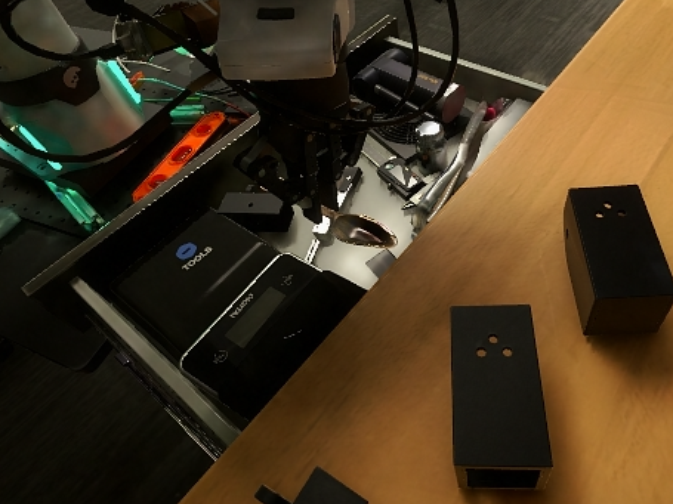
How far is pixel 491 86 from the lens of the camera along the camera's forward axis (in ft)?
2.020

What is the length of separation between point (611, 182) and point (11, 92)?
67.7cm

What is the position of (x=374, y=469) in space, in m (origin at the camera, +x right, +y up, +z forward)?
(0.026, -0.116, 0.281)

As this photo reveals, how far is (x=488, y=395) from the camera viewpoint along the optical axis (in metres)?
0.241

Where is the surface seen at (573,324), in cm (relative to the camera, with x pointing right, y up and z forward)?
(15.2, -4.4, 29.4)

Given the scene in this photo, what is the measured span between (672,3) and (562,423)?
46.9 centimetres

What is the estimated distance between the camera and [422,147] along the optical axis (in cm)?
56.7

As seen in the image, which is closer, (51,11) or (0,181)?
(51,11)

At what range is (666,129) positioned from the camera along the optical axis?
361 mm

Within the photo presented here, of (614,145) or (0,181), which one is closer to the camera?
(614,145)

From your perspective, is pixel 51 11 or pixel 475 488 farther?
pixel 51 11

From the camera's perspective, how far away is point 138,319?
0.544 m

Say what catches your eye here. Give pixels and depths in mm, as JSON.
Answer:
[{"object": "spoon", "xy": [351, 234], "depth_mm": 448}]

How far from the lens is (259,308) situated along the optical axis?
48.9 cm

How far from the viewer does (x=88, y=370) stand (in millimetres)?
630

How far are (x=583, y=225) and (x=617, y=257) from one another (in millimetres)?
28

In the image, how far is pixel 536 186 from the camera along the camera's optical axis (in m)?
0.361

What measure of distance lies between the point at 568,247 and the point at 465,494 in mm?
161
